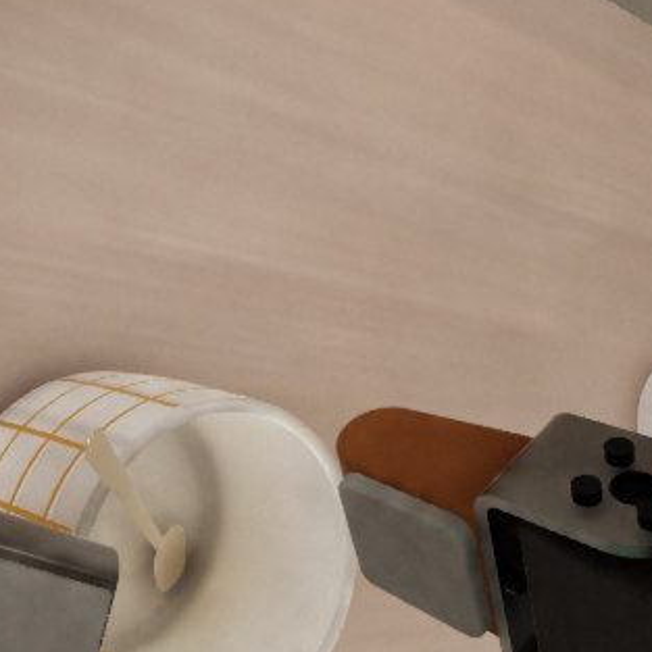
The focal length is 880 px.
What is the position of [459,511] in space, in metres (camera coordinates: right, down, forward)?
(0.018, 0.026, 0.125)

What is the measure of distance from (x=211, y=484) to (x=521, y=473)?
0.179m

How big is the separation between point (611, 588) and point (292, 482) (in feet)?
0.477

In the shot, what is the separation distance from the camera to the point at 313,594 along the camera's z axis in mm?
238

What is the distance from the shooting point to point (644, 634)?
10.8cm

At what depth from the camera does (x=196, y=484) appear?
0.933 feet

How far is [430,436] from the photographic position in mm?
140

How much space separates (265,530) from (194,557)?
0.033m

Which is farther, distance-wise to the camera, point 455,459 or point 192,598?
point 192,598

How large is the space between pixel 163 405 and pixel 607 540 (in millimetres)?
121

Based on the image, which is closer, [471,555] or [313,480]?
[471,555]

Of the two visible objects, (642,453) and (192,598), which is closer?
(642,453)

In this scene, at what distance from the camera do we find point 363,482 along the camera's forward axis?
0.446 ft

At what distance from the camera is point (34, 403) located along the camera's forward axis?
0.778 feet

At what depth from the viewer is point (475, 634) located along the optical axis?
0.436 feet

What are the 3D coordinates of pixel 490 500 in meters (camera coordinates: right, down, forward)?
(0.021, 0.023, 0.119)

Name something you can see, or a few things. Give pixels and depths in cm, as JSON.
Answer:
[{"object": "gold stirring spoon", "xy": [107, 457], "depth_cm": 16.6}]

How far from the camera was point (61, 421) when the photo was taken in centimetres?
21.6
